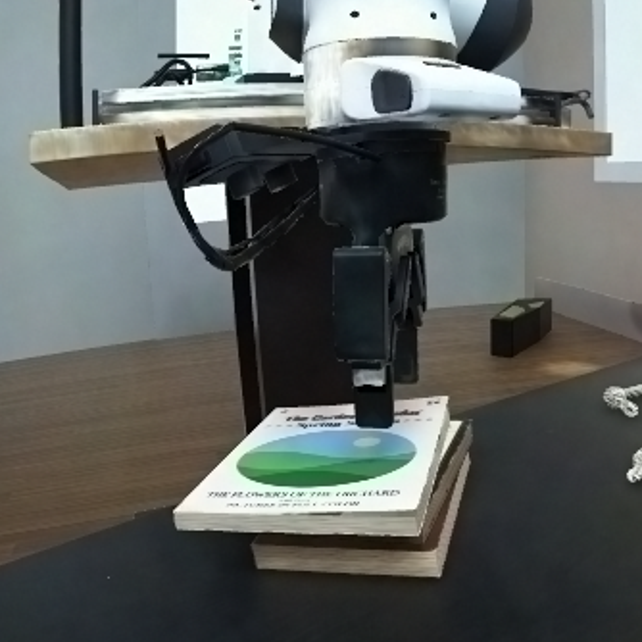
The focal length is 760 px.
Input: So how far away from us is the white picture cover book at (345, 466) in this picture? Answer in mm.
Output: 439
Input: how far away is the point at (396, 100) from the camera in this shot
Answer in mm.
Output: 372
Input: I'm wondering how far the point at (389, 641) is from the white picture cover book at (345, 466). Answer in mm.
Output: 127
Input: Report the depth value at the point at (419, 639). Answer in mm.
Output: 329
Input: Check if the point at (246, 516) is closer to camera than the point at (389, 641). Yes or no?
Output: No
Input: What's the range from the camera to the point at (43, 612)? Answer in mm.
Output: 383
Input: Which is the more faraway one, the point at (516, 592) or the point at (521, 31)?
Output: point at (521, 31)
